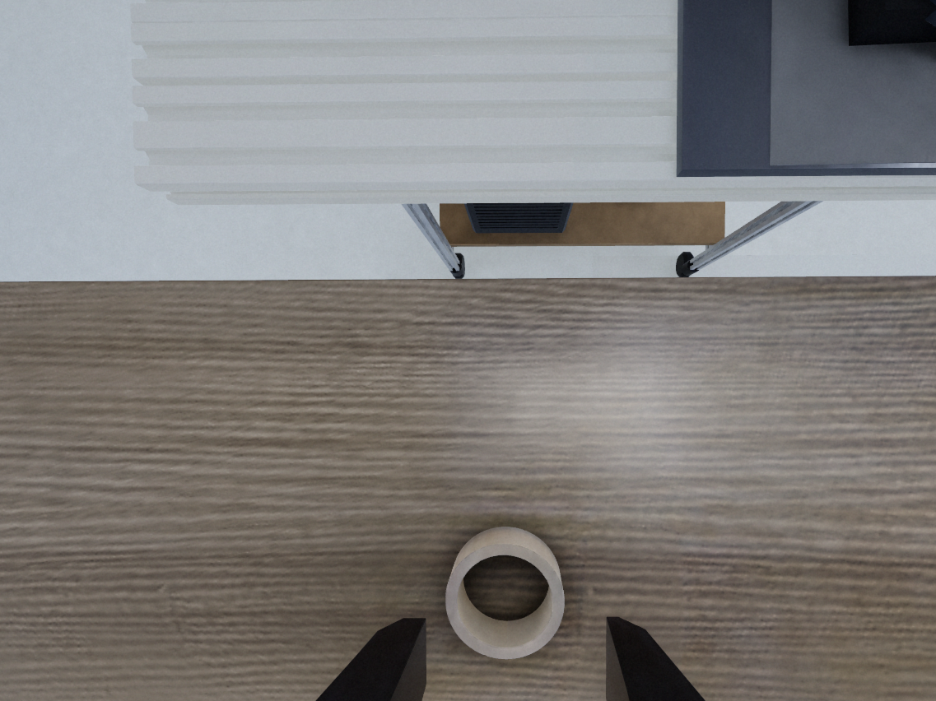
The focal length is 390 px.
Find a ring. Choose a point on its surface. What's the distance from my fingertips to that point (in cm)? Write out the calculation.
Where the fingertips would meet: pixel (514, 654), depth ~ 11.4 cm
Ring: pixel (476, 629), depth ~ 14.3 cm
Ahead = object depth - fingertip depth = 14.3 - 11.4 = 2.9 cm
Right of the fingertips ~ -1.4 cm
Down from the fingertips ~ 1.1 cm
Straight-line distance = sqrt(ahead**2 + right**2 + down**2) = sqrt(2.9**2 + (-1.4)**2 + 1.1**2) = 3.4 cm
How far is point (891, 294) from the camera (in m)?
0.149
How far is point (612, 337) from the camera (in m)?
0.151
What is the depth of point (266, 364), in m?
0.153
